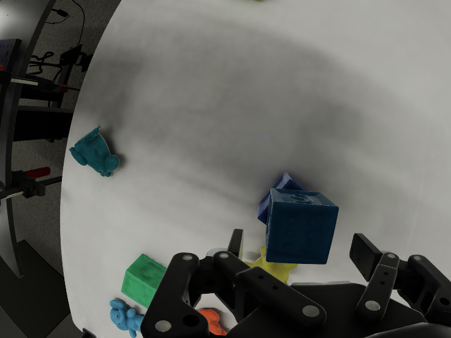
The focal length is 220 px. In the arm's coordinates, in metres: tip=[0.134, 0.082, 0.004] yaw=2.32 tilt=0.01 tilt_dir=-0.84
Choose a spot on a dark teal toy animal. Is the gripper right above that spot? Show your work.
Dark teal toy animal: pixel (101, 159)
Spot straight below the gripper: (296, 234)
Error right in the picture ≈ -0.249 m
Error up in the picture ≈ 0.042 m
Picture right, in the arm's axes = (cos(yaw), sin(yaw)) = (cos(2.32), sin(2.32)) = (-0.681, 0.732)
Picture up, in the arm's axes = (-sin(yaw), cos(yaw)) = (-0.732, -0.681)
Move = error right × picture right + error up × picture up = -0.249 × (-0.681, 0.732) + 0.042 × (-0.732, -0.681) = (0.139, -0.211) m
New position = tip + move = (0.134, 0.082) + (0.139, -0.211) = (0.273, -0.129) m
Distance to move = √(0.139² + (-0.211)²) = 0.253 m
Lined up (within 0.02 m)? 0.253 ≥ 0.02, so no
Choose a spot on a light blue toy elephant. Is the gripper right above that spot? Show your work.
Light blue toy elephant: pixel (121, 322)
Spot straight below the gripper: (296, 234)
Error right in the picture ≈ -0.274 m
Error up in the picture ≈ -0.263 m
Picture right, in the arm's axes = (cos(yaw), sin(yaw)) = (cos(2.32), sin(2.32)) = (-0.681, 0.732)
Picture up, in the arm's axes = (-sin(yaw), cos(yaw)) = (-0.732, -0.681)
Move = error right × picture right + error up × picture up = -0.274 × (-0.681, 0.732) + (-0.263) × (-0.732, -0.681) = (0.379, -0.021) m
New position = tip + move = (0.134, 0.082) + (0.379, -0.021) = (0.513, 0.061) m
Distance to move = √(0.379² + (-0.021)²) = 0.380 m
Lined up (within 0.02 m)? 0.380 ≥ 0.02, so no
